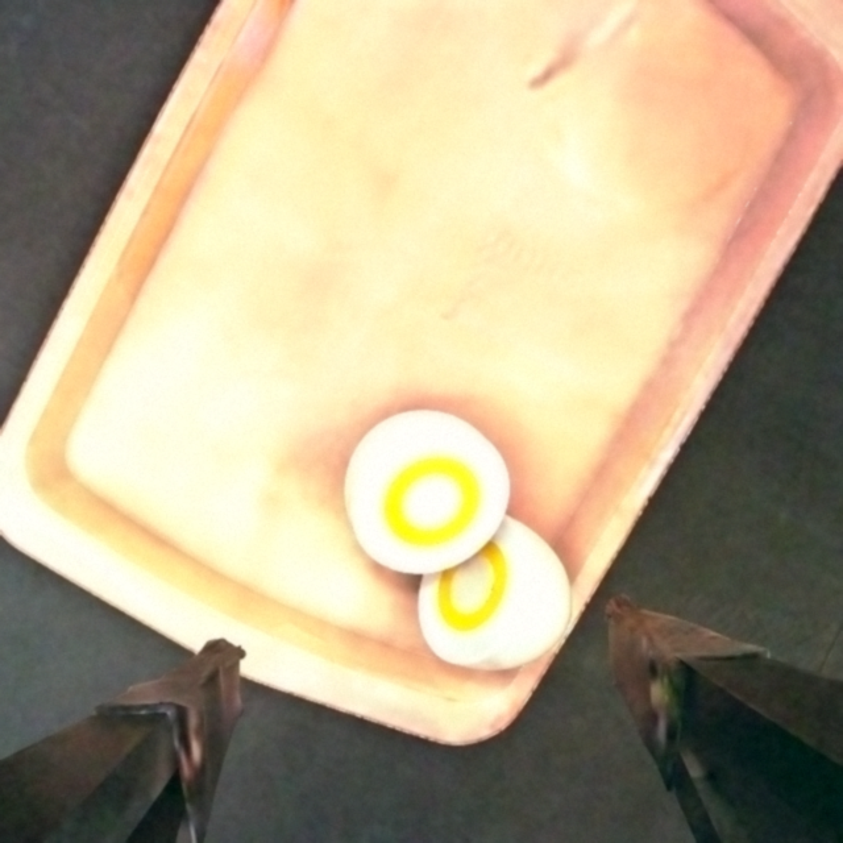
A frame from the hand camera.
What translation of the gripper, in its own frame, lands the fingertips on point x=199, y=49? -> Left by 46 mm, then up by 97 mm, then forward by 89 mm.
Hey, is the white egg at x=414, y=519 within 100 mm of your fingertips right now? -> Yes.
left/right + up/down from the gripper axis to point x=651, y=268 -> Right by 66 mm, then up by 45 mm.
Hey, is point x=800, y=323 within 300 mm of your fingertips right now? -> Yes.
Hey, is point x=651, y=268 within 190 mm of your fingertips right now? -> Yes.
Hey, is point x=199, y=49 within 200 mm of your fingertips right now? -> Yes.
